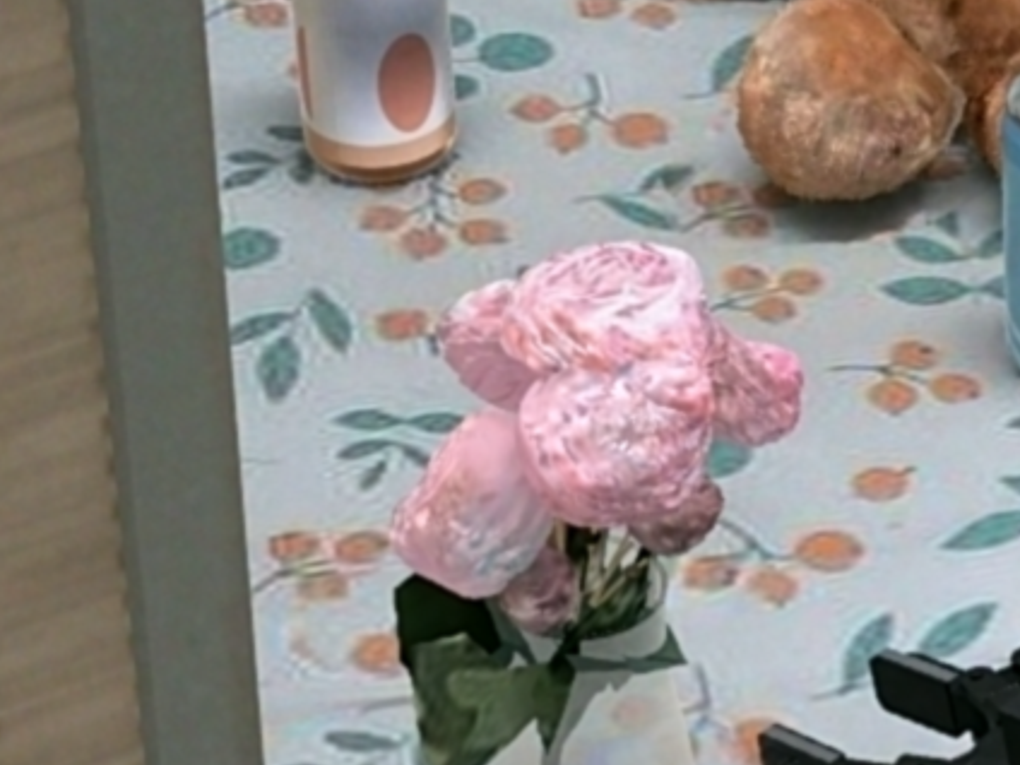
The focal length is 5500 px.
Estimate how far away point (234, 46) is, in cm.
254.3
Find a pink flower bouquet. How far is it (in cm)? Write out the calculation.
Position in the image: (612, 328)
Opposite edges: (537, 730), (645, 243)
Span in the image = √((645 - 537)² + (730 - 243)²) = 499 px
Actual span ≈ 17.3 cm
Depth = focal length × actual span / span in the image = 5500 × 17.3 / 499 = 190.7 cm
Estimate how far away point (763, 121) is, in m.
2.380
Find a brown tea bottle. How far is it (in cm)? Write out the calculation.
Position in the image: (395, 32)
Opposite edges: (293, 18), (447, 6)
Span in the image = √((447 - 293)² + (18 - 6)²) = 154 px
Actual span ≈ 6.7 cm
Depth = focal length × actual span / span in the image = 5500 × 6.7 / 154 = 239.3 cm
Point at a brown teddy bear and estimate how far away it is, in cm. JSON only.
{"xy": [903, 44], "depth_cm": 239.4}
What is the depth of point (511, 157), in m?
2.465
